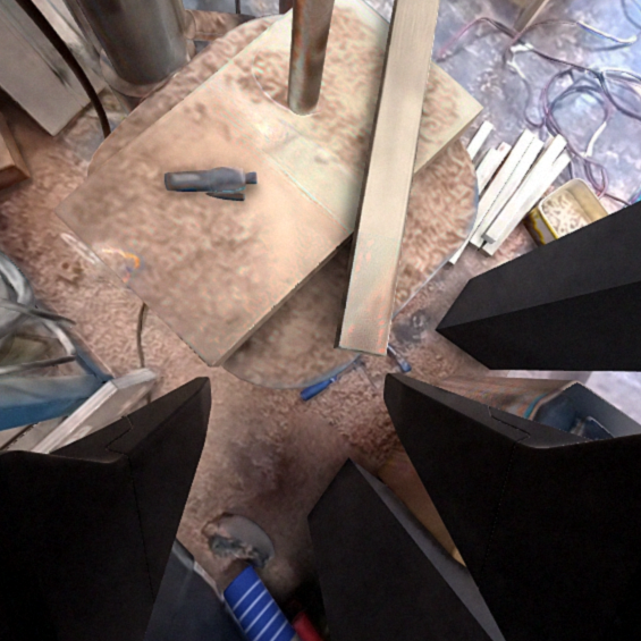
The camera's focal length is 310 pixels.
- What's the left-right, up-down, front-back correction to get the jaws on the light wooden strip @ 385,204?
- 61 mm right, 68 mm up and 102 mm forward to reach the light wooden strip @ 385,204.
- how much further forward from the fingertips to point 150,67
- Around 227 mm forward.
- What's the lateral misalignment of point 403,36 relative to the jaws?
- About 81 mm right.
- Current distance from fingertips to point 337,634?
- Looks like 382 mm.
- Is point 150,67 located at the right of the gripper, in this picture?
- no
- Point 403,36: still ahead of the fingertips after they advance 100 mm in the direction they face?
- yes
